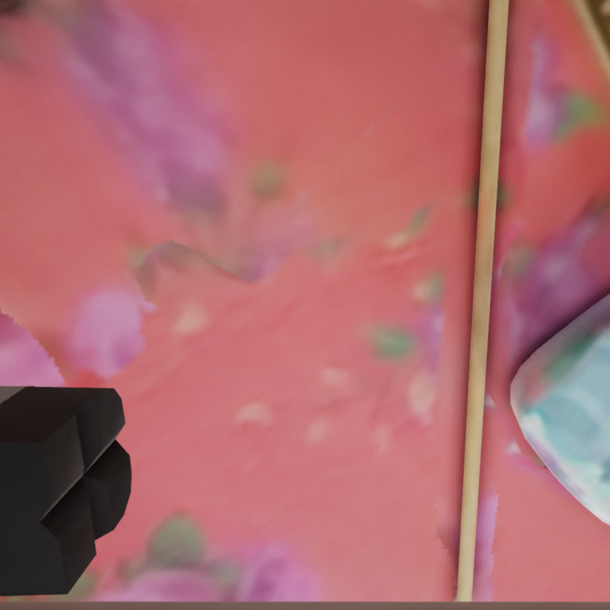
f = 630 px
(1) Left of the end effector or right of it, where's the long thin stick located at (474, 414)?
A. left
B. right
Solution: B
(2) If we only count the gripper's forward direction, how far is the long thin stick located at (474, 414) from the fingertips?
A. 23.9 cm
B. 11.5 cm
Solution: A
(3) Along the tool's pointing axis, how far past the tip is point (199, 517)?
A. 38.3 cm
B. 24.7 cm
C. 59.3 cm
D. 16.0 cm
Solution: B
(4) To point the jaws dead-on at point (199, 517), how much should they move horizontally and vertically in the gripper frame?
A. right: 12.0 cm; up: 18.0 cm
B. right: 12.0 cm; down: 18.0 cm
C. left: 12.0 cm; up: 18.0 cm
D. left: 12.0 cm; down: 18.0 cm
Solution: D
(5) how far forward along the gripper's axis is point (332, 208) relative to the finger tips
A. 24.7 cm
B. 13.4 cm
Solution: A
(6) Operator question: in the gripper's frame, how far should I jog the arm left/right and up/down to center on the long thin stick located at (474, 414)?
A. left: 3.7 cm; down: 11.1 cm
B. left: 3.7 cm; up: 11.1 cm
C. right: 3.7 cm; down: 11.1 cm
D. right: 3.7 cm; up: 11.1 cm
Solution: C
